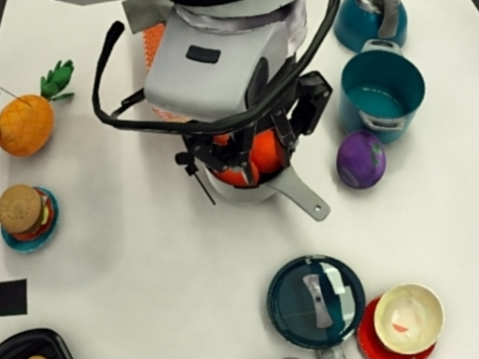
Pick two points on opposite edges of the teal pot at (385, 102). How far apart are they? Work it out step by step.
Physical span ≈ 11.5 cm
Edges: (340, 77), (420, 105)
Span in the image = sqrt((420 - 340)^2 + (105 - 77)^2) = 85 px
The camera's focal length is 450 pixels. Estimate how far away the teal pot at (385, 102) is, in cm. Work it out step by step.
Distance from the camera = focal length * physical span / span in the image = 450 * 11.5 / 85 = 60.9 cm
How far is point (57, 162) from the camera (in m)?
0.61
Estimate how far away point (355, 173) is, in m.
0.56
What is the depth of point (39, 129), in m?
0.58
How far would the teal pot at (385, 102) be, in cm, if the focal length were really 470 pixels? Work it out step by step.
Distance from the camera = focal length * physical span / span in the image = 470 * 11.5 / 85 = 63.6 cm
